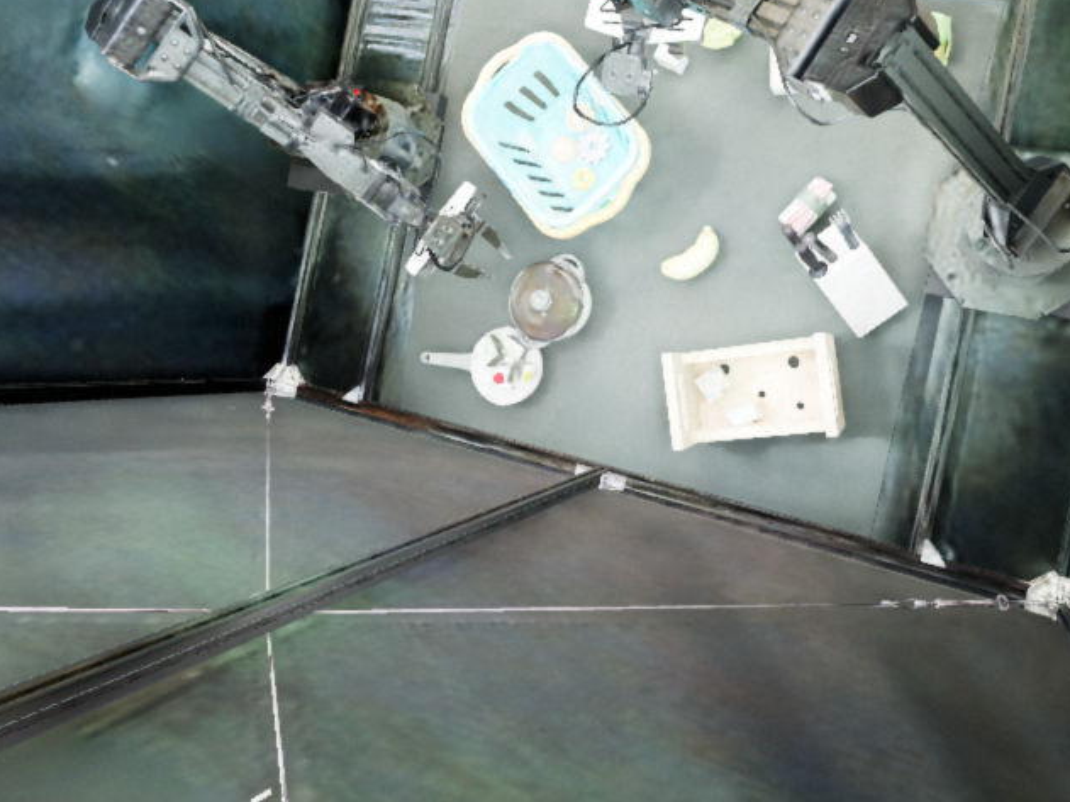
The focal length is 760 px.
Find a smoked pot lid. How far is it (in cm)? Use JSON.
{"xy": [546, 294], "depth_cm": 109.5}
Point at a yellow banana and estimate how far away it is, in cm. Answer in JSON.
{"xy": [694, 263], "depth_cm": 106.2}
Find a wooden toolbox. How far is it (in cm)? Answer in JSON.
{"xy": [818, 409], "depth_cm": 102.2}
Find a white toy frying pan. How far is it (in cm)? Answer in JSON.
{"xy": [480, 375], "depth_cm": 119.1}
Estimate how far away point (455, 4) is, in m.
1.254
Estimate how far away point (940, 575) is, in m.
0.954
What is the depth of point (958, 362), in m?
0.964
